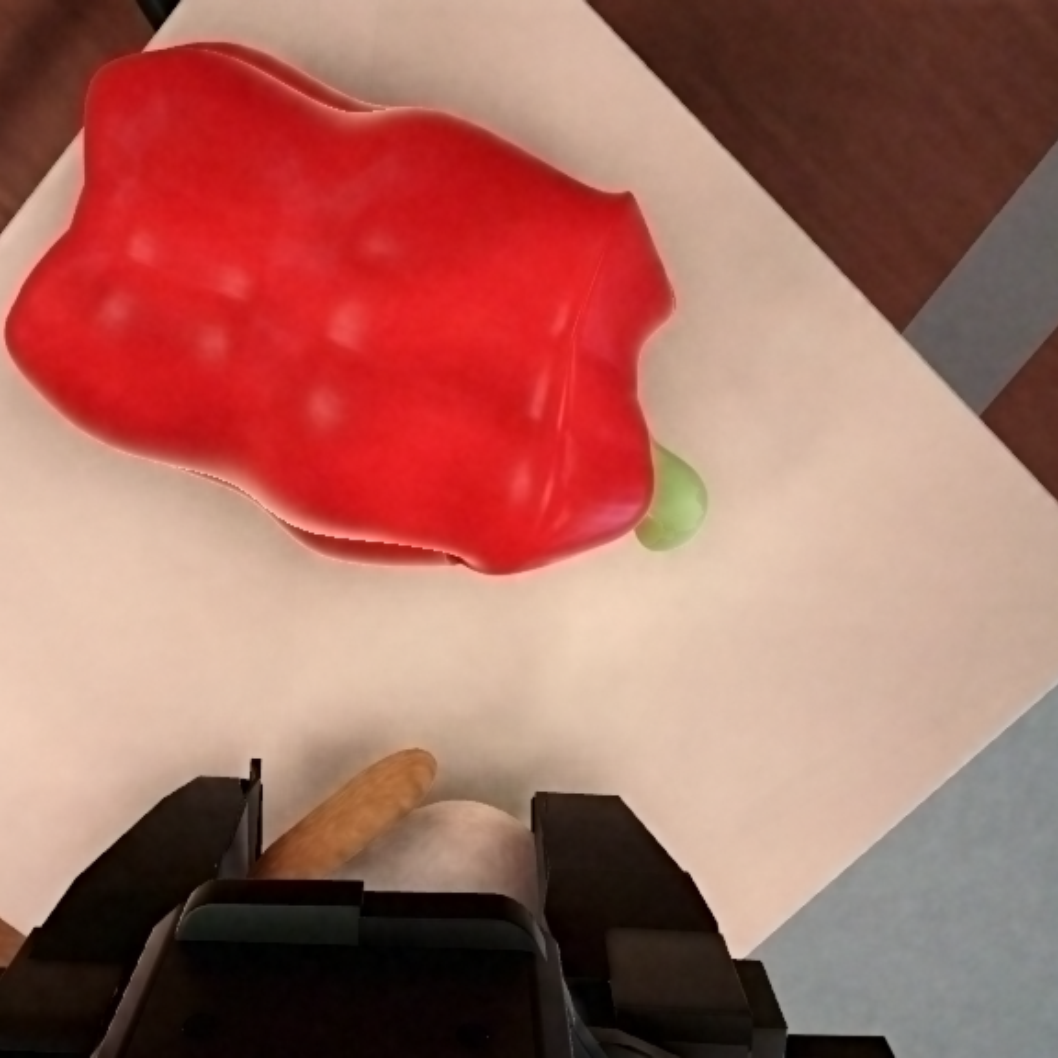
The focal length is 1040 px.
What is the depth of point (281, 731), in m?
0.151
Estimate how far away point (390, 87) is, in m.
0.127
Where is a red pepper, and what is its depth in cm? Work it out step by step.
Pixel: (500, 331)
Edge pixels: (71, 222), (650, 428)
Size in the image = sqrt((650 - 71)^2 + (428 - 222)^2) = 615 px
Physical size: about 5.7 cm
Depth = focal length * physical size / size in the image = 1040 * 5.7 / 615 = 9.6 cm
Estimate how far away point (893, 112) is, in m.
0.224
